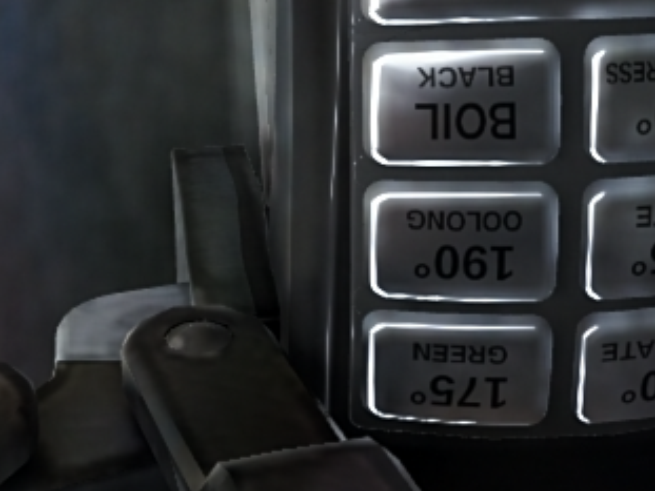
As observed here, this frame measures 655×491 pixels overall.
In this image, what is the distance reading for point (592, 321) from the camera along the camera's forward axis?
11.9cm

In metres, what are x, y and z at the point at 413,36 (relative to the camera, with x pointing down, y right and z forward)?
(-0.015, 0.006, 0.114)

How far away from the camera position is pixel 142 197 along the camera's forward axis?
17.9 cm

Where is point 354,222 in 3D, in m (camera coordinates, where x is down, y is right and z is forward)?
(-0.002, 0.002, 0.118)

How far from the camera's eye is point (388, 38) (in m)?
0.11

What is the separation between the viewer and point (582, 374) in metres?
0.12

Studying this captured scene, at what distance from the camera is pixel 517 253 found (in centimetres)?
11.6

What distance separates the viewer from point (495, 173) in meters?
0.12

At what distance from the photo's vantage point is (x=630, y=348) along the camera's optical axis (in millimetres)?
120

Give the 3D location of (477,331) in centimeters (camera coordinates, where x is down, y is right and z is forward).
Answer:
(0.6, 1.1, 11.9)

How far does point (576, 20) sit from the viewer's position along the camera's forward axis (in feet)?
0.37

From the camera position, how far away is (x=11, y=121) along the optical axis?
191mm
